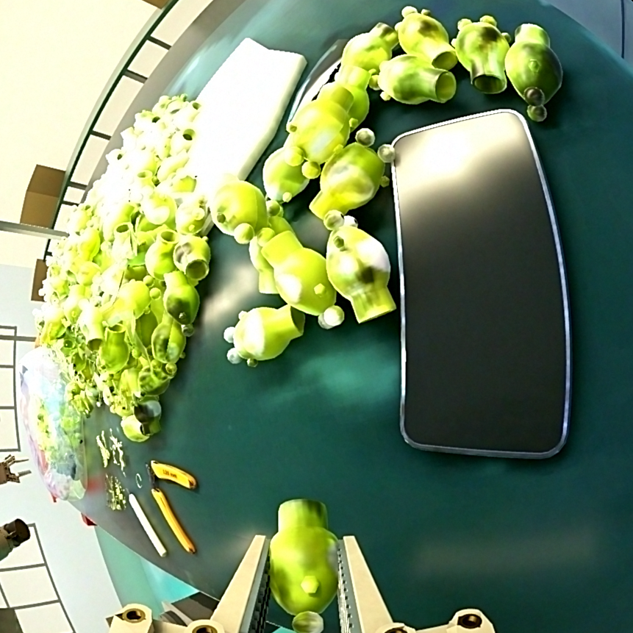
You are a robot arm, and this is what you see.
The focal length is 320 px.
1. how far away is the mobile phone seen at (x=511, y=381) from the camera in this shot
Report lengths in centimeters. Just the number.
11.6
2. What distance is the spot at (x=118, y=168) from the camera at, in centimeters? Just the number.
38.8
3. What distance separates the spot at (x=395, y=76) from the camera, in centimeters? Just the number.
14.4
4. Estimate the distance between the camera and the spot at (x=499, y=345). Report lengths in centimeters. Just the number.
12.1
